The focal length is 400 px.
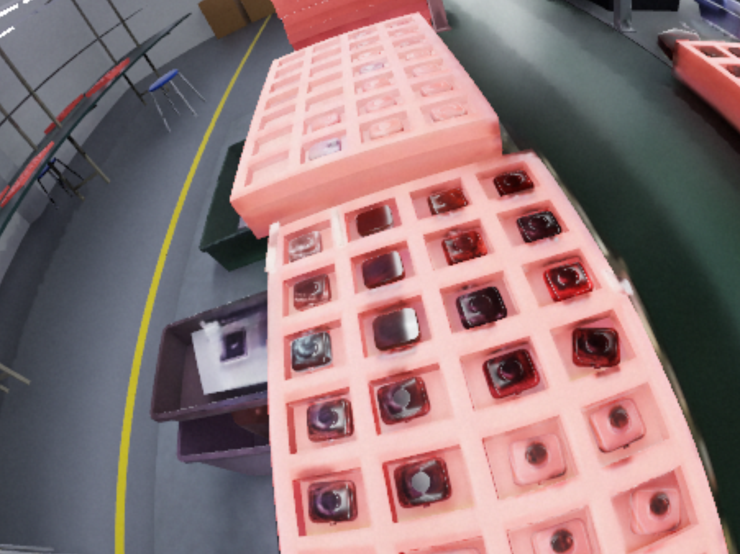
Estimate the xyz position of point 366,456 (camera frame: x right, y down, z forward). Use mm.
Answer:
(-4, 136, 281)

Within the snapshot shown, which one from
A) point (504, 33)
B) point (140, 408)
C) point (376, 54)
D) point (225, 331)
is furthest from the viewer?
point (140, 408)

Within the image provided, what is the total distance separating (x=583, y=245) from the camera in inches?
12.96

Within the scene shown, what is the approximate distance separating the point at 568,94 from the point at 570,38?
25.8 centimetres

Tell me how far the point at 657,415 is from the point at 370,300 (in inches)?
10.51

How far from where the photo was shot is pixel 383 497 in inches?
10.15

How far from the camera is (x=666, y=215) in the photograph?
345mm

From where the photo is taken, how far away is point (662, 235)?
334 mm

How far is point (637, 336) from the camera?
263mm

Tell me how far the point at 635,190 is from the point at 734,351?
213 millimetres

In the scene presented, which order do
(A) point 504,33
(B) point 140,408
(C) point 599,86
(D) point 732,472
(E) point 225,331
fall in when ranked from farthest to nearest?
(B) point 140,408, (E) point 225,331, (A) point 504,33, (C) point 599,86, (D) point 732,472

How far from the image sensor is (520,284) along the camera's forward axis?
1.072 ft

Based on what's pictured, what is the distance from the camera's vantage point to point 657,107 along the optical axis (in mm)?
452

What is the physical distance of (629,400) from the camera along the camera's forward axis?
9.46 inches

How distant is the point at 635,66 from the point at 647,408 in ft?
2.039

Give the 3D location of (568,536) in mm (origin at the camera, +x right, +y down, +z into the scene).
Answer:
(132, 171, 200)

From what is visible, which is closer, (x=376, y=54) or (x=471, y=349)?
(x=471, y=349)

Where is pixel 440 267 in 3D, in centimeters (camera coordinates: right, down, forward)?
(6.8, -0.9, 37.9)

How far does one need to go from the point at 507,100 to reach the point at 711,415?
50.4 cm

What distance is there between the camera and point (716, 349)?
0.823 feet

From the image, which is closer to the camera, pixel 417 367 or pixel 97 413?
pixel 417 367

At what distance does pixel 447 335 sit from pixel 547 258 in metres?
0.118
